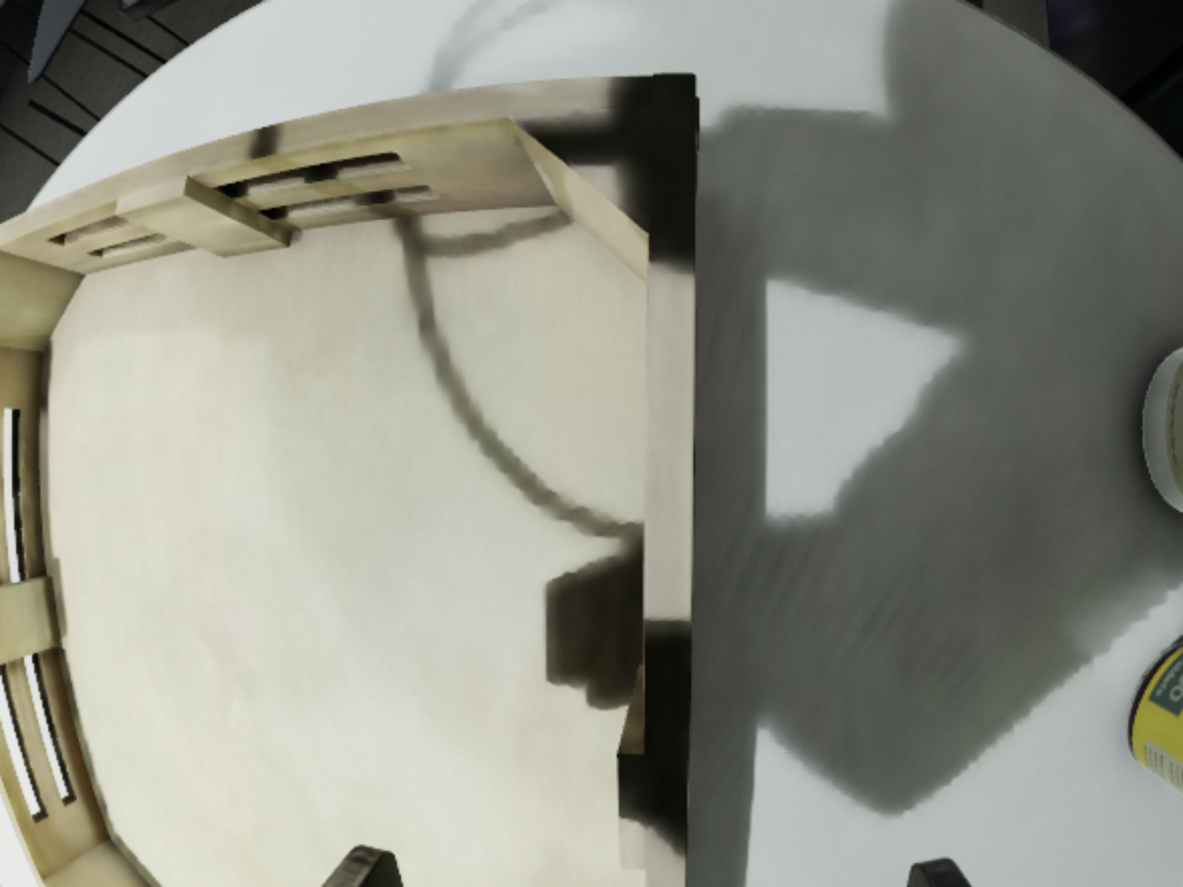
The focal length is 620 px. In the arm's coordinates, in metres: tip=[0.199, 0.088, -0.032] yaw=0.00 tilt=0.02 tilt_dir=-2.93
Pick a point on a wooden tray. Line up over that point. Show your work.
Wooden tray: at (277, 636)
Going straight down, the gripper lands at: (655, 827)
Offset right in the picture ~ -0.124 m
Offset up in the picture ~ 0.017 m
Picture right, in the arm's axes = (cos(yaw), sin(yaw)) = (cos(0.00), sin(0.00)) = (1.000, 0.000)
Picture up, in the arm's axes = (-sin(yaw), cos(yaw)) = (0.000, 1.000)
Move = offset right * picture right + offset up * picture up = -0.124 * (1.000, 0.000) + 0.017 * (0.000, 1.000) = (-0.124, 0.017) m
Target = tip + move = (0.199, 0.088) + (-0.124, 0.017) = (0.075, 0.105) m
Length of the move = sqrt((-0.124)**2 + 0.017**2) = 0.125 m
Lined up to begin with (within 0.02 m)? 0.125 >= 0.02, so no
